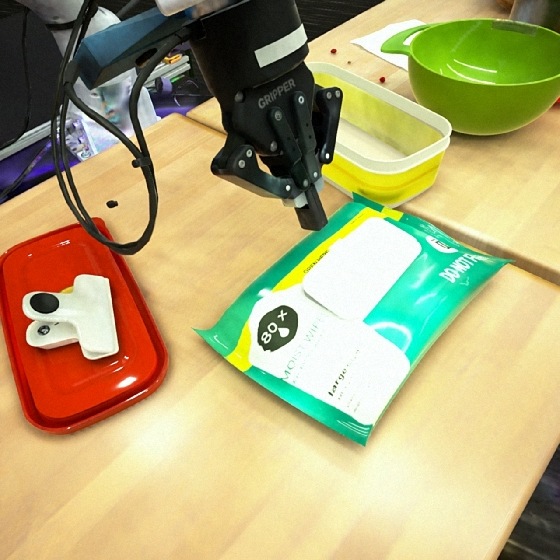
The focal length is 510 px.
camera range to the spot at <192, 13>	12.3 in
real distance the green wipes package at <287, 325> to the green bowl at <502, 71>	20.0 in
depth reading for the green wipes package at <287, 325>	15.4 in
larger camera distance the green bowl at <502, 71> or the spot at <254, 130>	the green bowl at <502, 71>
